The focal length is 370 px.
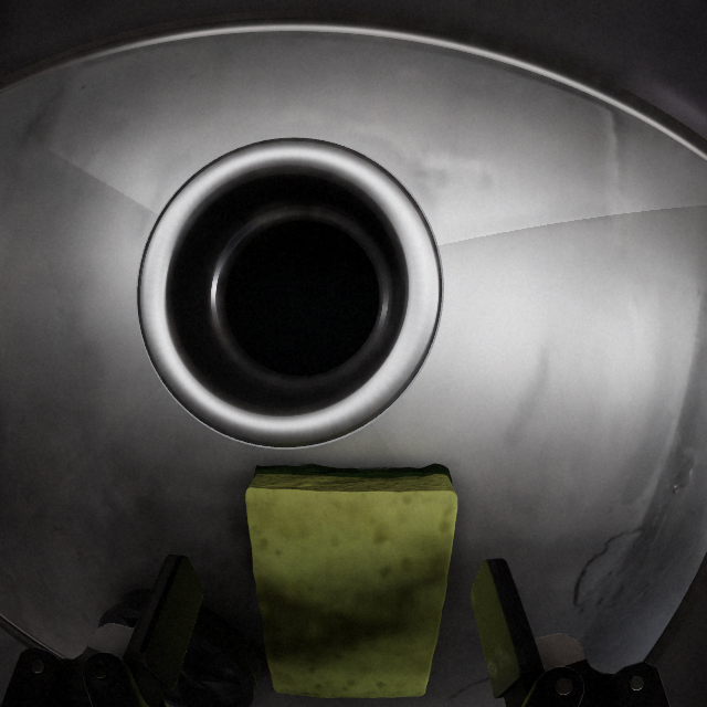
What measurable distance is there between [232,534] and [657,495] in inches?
7.58

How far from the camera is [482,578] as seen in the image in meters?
0.09

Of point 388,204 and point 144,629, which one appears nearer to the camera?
point 144,629

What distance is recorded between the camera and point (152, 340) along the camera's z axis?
0.412 feet

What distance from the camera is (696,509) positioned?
12.2 centimetres

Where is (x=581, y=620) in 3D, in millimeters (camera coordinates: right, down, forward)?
(118, 138, 128)

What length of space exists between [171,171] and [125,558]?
0.17 m

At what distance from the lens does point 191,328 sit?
142 millimetres

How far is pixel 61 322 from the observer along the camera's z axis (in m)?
0.12

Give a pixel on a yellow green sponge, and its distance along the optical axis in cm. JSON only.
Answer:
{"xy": [328, 587], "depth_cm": 11.1}

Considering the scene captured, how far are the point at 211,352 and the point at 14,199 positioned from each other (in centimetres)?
14.0

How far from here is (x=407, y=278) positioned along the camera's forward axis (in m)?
0.12

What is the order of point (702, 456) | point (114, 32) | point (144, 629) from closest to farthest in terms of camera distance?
point (144, 629) < point (114, 32) < point (702, 456)

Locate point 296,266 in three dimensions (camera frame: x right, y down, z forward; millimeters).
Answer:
(-40, -61, 251)

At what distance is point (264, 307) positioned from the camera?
10.00 inches

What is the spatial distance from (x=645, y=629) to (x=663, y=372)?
0.17m

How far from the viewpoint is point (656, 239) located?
115 millimetres

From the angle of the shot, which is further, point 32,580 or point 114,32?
point 32,580
